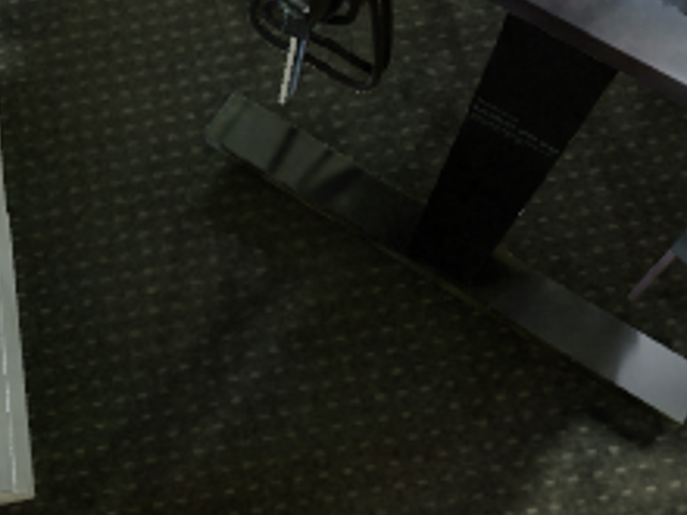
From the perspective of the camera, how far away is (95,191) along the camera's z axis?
1201mm

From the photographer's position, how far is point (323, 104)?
4.120 feet

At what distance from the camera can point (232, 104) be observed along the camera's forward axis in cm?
117.5

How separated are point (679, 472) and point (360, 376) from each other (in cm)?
36.3

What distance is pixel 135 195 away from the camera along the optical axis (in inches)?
47.38

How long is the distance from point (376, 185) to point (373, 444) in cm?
29.8

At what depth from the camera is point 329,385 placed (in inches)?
45.33

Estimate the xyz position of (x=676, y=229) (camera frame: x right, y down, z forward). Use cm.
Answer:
(39.7, -3.7, 123.5)

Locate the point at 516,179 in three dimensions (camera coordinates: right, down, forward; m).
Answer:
(0.142, -0.067, 0.834)

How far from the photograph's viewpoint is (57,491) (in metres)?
1.09

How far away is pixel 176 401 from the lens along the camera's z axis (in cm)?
113.4

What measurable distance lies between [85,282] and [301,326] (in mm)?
269

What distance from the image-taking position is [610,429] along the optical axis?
115.9 cm

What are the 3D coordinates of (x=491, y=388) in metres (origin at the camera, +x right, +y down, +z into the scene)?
(0.167, 0.149, 1.163)

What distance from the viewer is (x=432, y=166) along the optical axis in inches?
48.80
